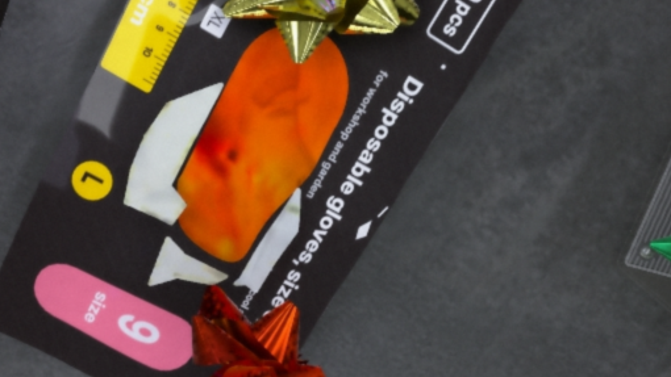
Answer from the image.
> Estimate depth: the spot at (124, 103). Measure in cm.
16.6
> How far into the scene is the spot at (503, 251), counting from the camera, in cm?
26.2
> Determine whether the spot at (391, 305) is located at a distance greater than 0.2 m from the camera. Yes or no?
yes
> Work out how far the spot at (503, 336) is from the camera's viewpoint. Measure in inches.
10.9
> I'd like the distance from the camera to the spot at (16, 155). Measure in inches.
8.7
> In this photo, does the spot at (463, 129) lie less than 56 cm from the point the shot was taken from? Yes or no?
yes
